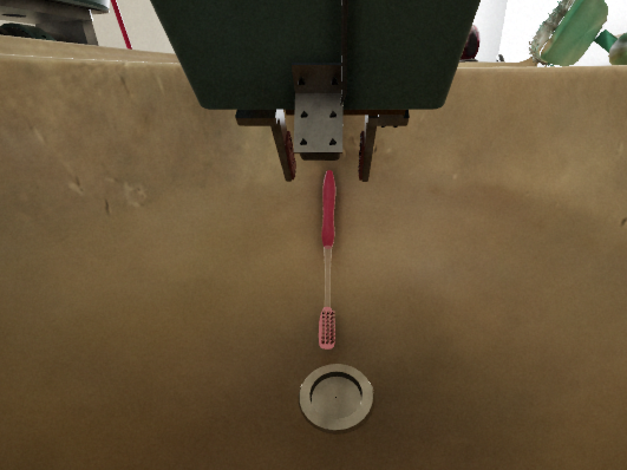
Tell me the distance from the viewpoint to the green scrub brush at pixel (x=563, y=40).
roughly 271 mm
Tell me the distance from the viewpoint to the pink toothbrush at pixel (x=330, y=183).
roughly 333 mm
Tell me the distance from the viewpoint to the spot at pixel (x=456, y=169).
roughly 309 mm
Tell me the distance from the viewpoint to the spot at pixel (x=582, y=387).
roughly 168 mm
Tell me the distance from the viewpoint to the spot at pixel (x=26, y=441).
roughly 153 mm
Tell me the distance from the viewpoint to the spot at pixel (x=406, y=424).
roughly 196 mm
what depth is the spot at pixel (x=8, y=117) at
roughly 225 mm
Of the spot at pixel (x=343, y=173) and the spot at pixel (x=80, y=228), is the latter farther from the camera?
no
